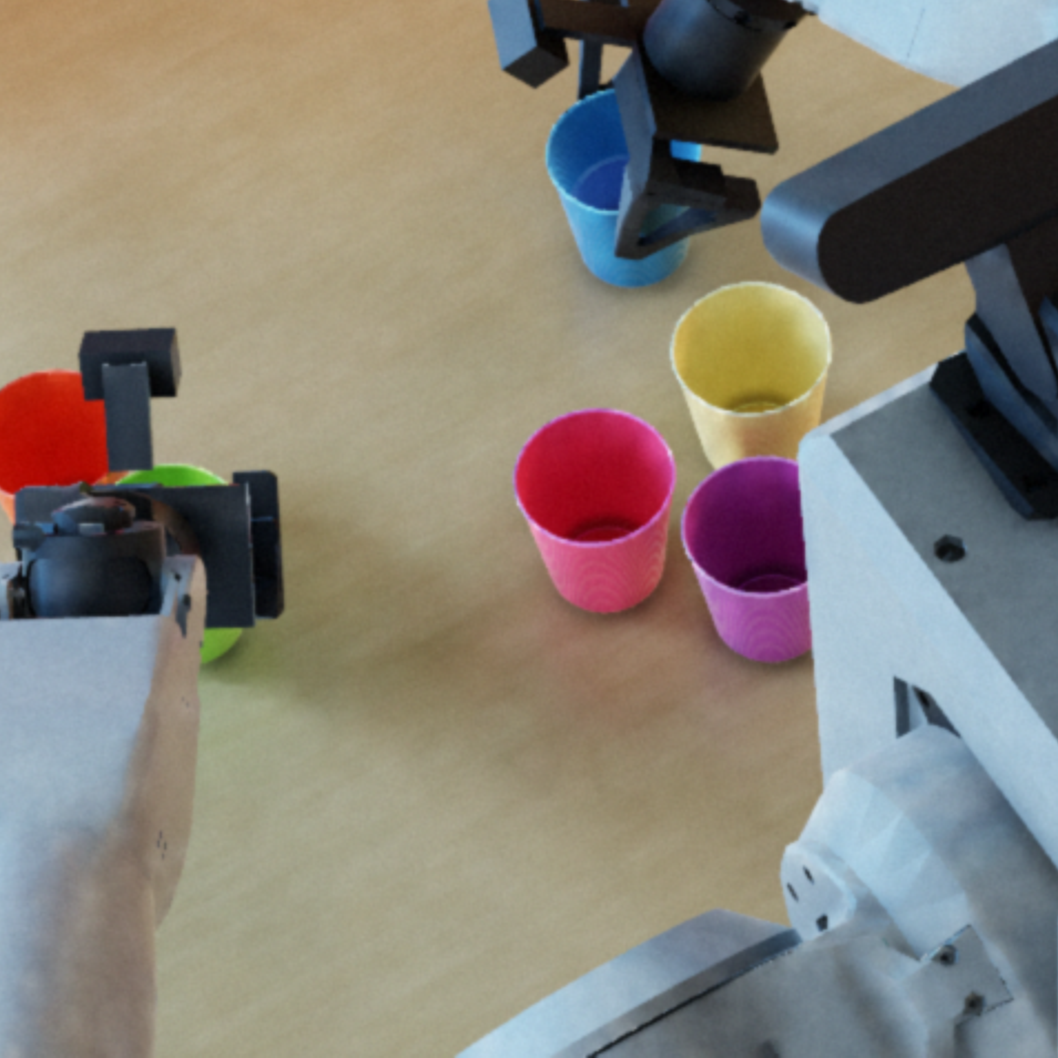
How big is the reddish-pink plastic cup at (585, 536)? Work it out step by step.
True size ≈ 9.7 cm
Endpoints: (576, 605), (604, 408)
Size in pixels = sqrt((604 - 576)^2 + (605 - 408)^2) = 199 px
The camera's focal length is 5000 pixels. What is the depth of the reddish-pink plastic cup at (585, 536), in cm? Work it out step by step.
Depth = focal length * true size / size in pixels = 5000 * 9.7 / 199 = 243.7 cm
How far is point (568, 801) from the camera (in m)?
2.33
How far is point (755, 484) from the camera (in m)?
2.34
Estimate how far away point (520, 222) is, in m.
2.52
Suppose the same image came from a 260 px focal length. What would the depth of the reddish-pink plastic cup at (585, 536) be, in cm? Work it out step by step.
Depth = focal length * true size / size in pixels = 260 * 9.7 / 199 = 12.7 cm
